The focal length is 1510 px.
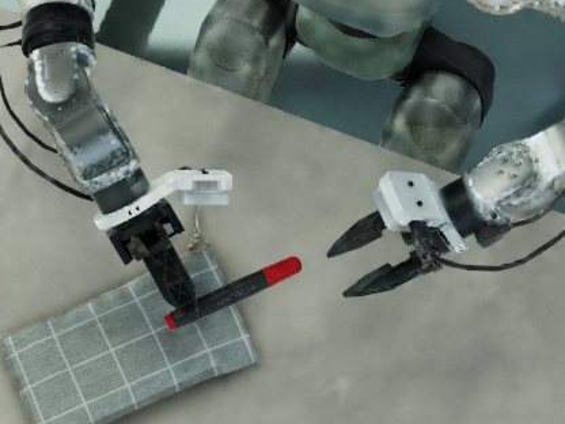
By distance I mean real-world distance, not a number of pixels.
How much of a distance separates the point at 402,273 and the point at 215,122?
0.941ft

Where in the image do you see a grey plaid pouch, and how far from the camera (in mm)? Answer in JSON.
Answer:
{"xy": [91, 367], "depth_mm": 1384}

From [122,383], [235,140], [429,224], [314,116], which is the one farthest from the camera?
[314,116]

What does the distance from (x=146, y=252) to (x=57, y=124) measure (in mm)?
132

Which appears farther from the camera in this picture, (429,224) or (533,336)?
(533,336)

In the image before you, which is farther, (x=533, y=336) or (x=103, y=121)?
(x=533, y=336)

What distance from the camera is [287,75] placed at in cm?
235.1

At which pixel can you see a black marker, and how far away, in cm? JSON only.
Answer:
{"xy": [212, 301], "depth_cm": 134.5}

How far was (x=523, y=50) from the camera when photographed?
2373 mm

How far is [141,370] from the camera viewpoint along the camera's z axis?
138.6 centimetres

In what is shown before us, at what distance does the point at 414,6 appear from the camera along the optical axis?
4.349 feet

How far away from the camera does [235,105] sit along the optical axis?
1.504 meters

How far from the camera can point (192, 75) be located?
5.564 ft

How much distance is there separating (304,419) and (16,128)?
401mm

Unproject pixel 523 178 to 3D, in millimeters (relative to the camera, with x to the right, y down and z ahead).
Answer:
(205, -28, 1282)

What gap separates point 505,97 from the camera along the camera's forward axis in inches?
92.46

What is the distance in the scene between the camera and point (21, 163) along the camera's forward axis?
4.856 ft

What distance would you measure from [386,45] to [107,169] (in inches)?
15.84

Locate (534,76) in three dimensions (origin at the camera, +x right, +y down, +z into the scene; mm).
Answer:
(395, -212, 2360)
